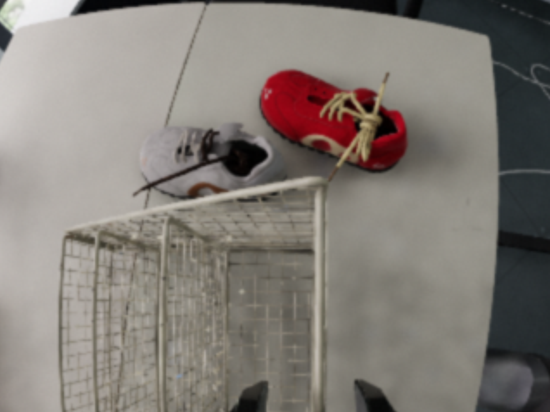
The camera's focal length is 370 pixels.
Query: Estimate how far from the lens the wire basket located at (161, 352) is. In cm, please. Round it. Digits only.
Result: 19
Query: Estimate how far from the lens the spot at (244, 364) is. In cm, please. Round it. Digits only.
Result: 36
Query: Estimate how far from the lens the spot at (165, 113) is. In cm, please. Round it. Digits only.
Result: 44
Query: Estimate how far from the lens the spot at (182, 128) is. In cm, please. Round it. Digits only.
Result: 40
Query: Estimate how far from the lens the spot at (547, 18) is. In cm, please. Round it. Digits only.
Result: 128
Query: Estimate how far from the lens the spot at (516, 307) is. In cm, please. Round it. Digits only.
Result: 103
